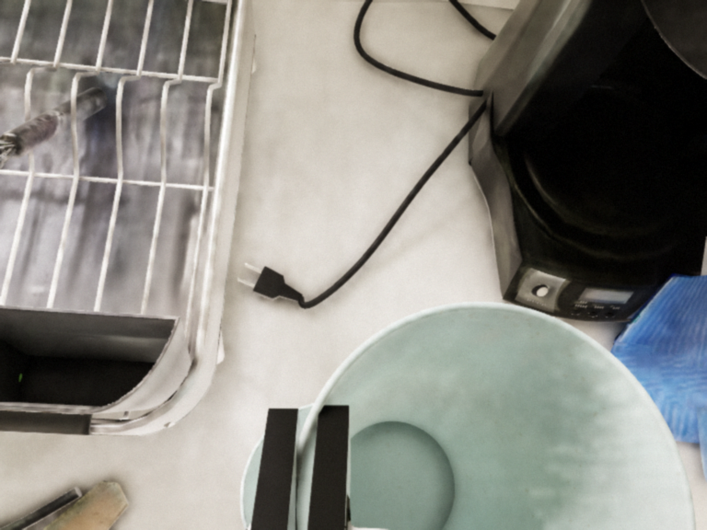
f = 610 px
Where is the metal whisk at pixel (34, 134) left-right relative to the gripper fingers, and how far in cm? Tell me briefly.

Something like 19.2 centimetres to the left.

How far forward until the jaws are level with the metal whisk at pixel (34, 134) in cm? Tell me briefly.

About 27.3 centimetres.

